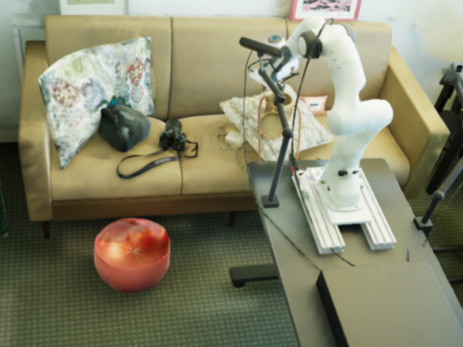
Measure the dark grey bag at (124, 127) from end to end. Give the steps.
Real span: about 22.8 cm
Opposite edges: (104, 107), (139, 142)
Span in pixels = sqrt((139 - 104)^2 + (142 - 107)^2) = 49 px
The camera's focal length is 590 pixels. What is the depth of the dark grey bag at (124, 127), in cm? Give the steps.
Distance = focal length * real span / span in pixels = 590 * 22.8 / 49 = 274.5 cm
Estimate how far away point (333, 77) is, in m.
2.099
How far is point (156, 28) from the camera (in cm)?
285.9
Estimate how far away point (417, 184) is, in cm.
307.0
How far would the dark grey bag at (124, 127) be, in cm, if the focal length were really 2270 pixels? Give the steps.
Distance = focal length * real span / span in pixels = 2270 * 22.8 / 49 = 1056.2 cm
